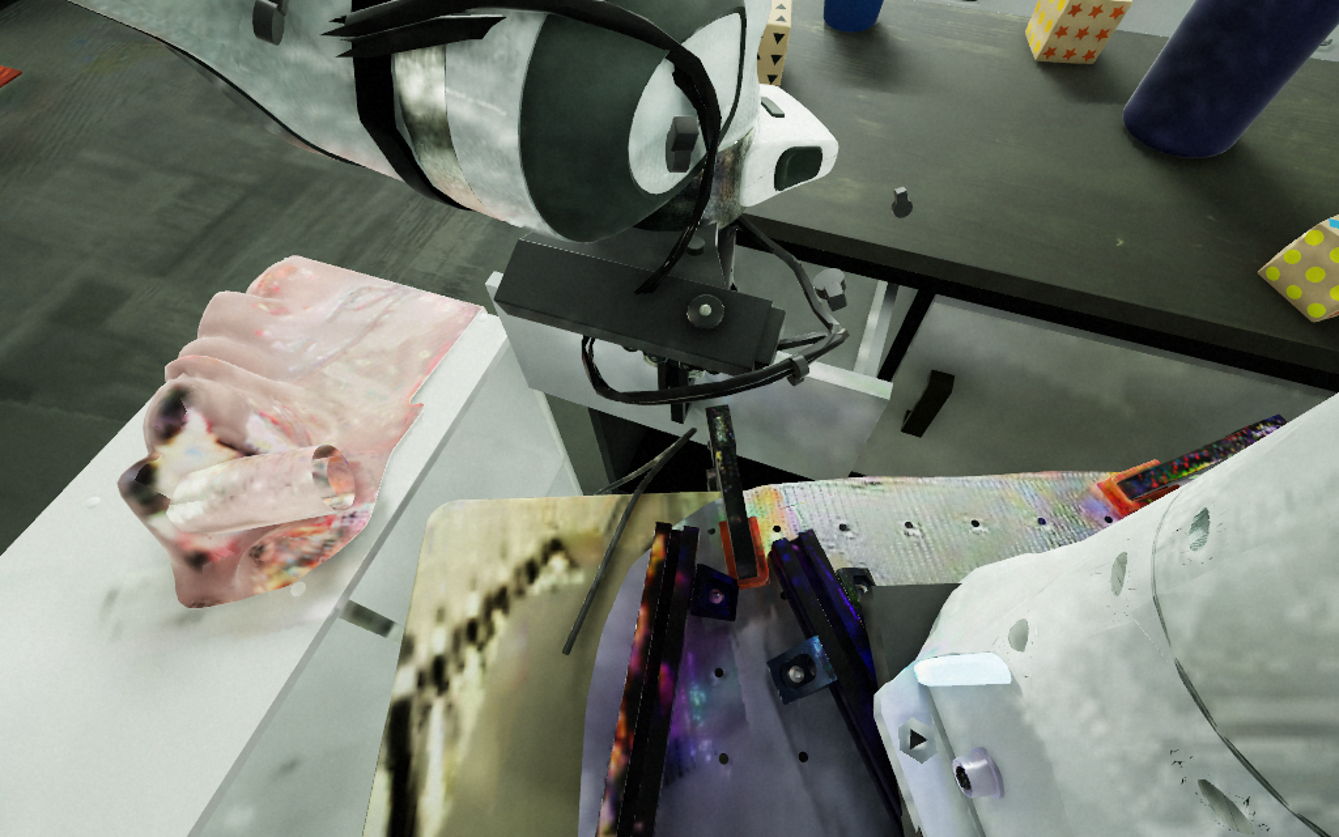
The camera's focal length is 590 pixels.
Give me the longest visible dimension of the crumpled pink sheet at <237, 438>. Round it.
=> 14 inches
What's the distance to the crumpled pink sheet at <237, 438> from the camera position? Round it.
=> 18 inches
